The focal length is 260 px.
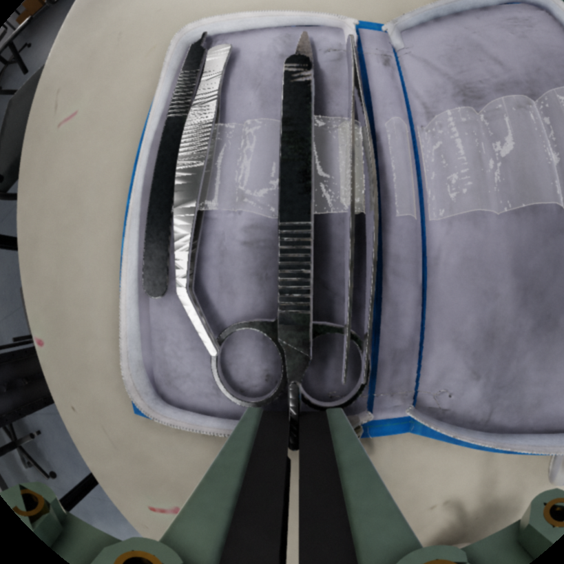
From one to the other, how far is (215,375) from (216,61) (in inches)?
4.29

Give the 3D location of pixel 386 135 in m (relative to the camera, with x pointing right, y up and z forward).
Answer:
(0.033, 0.047, 0.070)

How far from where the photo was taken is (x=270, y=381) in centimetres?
7.5

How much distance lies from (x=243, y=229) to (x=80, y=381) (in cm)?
9.6

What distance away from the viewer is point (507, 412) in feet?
0.16

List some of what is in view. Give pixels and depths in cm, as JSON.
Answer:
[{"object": "straight tweezers", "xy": [371, 270], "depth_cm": 6.4}, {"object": "scissors", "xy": [269, 329], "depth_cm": 7.1}, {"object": "curved tweezers", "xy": [189, 167], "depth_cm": 6.9}]

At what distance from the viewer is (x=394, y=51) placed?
70mm

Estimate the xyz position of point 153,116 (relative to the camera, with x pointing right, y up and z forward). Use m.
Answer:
(-0.048, 0.058, 0.073)

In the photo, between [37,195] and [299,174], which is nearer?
[299,174]

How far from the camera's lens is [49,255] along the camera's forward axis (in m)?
0.08

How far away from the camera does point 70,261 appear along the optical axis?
0.08 m

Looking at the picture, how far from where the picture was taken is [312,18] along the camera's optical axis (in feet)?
0.22

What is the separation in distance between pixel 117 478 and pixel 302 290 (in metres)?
0.13

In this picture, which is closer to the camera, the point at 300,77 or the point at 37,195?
the point at 300,77

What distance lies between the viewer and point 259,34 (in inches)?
2.93

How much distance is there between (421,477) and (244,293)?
0.10 meters

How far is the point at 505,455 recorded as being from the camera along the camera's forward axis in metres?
0.07
